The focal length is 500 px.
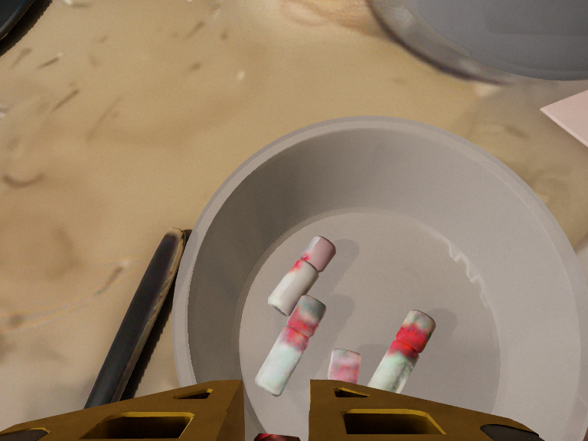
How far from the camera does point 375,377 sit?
0.134m

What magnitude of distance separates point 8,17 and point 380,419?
224 millimetres

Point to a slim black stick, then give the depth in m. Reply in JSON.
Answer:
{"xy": [169, 252], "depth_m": 0.161}

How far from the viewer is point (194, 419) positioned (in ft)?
0.203

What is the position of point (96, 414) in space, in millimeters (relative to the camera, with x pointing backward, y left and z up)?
(-64, 25, -25)

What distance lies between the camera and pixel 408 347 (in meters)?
0.135

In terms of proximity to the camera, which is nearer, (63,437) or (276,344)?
(63,437)

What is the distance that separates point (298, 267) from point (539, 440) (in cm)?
9.8

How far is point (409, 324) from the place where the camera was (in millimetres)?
138

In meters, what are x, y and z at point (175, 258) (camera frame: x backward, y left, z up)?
(-0.161, 0.038, -0.012)

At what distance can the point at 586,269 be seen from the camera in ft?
0.394

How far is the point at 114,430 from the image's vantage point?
0.064m

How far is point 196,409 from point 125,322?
9.5 centimetres

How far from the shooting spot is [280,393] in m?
0.137

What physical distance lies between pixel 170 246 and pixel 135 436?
0.329ft

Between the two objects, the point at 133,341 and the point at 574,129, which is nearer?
the point at 133,341

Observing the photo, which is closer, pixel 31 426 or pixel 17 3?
pixel 31 426

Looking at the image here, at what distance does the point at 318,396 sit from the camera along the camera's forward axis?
2.83 inches
